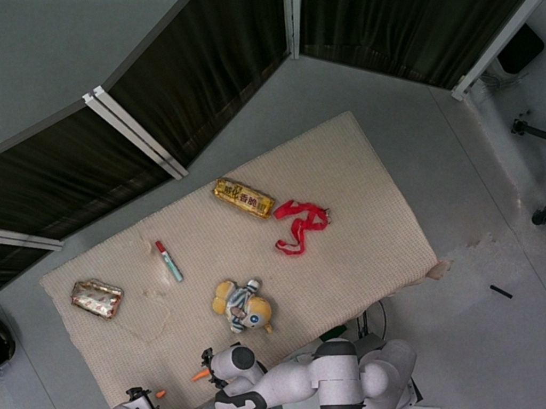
How far away does point x=331, y=235 sit from the point where this was shot?
1. 6.77 m 2. 3.35 m
2.

What's the depth of the red lanyard ribbon located at x=315, y=209 in this frame?
1. 7.12 m 2. 1.57 m 3. 3.35 m
3.

The shiny package located at x=90, y=297 closer than 2 m to the lens?
1. No 2. Yes
1.

At what distance from the camera does point x=216, y=399 appear?
1. 1.92 m 2. 2.93 m
2.

Quick one: depth of point x=1, y=161?
1. 2.51 m 2. 1.71 m 3. 1.17 m 4. 3.68 m
1.

